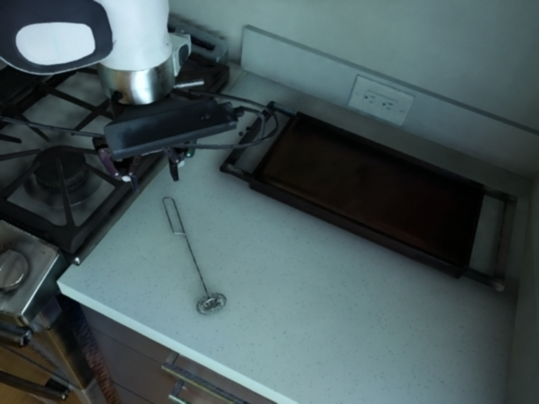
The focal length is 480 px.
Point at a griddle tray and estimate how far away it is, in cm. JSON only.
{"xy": [382, 201], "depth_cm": 85.9}
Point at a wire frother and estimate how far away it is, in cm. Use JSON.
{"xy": [201, 305], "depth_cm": 68.9}
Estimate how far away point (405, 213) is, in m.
0.85
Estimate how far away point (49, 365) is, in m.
0.97
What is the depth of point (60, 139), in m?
0.93
